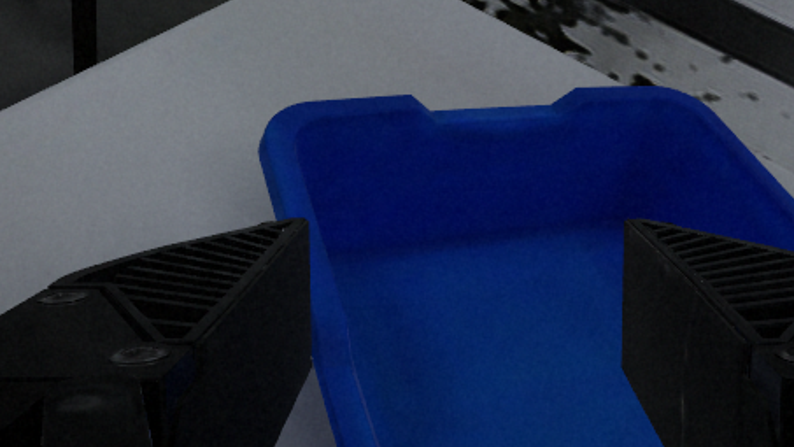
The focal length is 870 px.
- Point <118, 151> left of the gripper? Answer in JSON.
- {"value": true}
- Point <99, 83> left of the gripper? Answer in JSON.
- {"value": true}
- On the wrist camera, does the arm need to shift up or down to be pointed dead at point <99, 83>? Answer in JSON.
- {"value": "up"}
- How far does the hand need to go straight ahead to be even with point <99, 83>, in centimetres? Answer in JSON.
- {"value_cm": 32.5}
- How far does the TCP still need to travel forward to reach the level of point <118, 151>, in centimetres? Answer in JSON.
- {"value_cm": 28.6}
